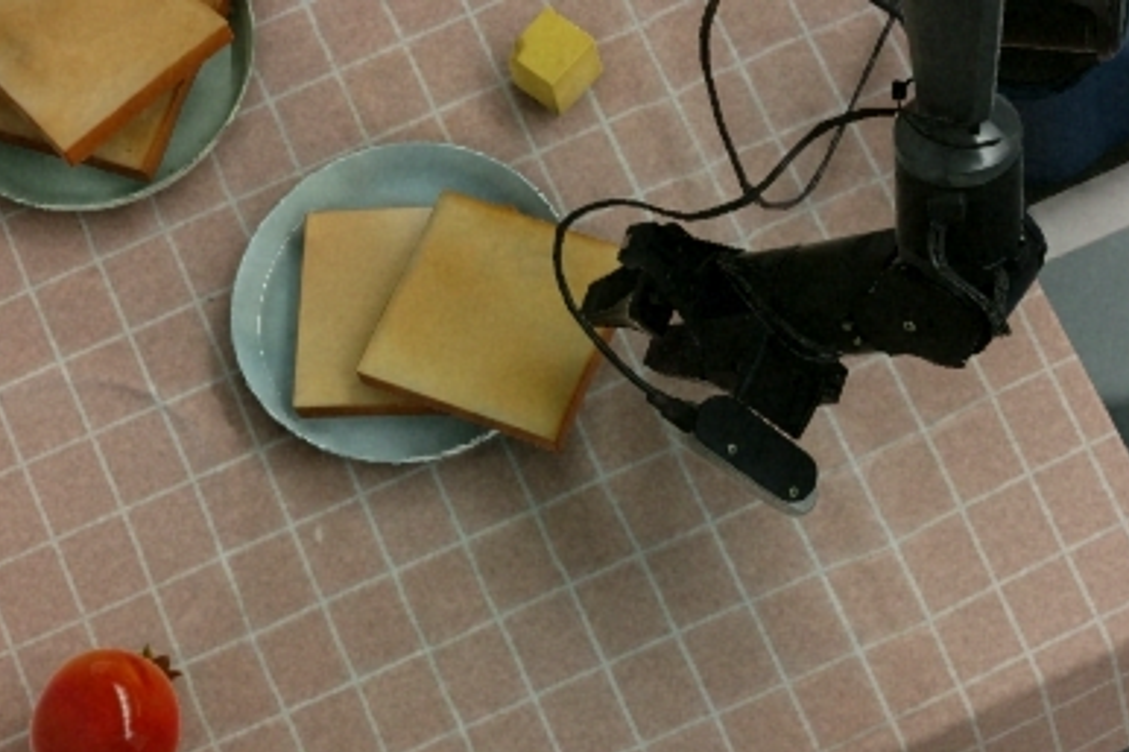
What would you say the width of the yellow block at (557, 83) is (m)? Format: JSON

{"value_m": 0.05}

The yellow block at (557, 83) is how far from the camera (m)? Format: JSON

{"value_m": 2.13}

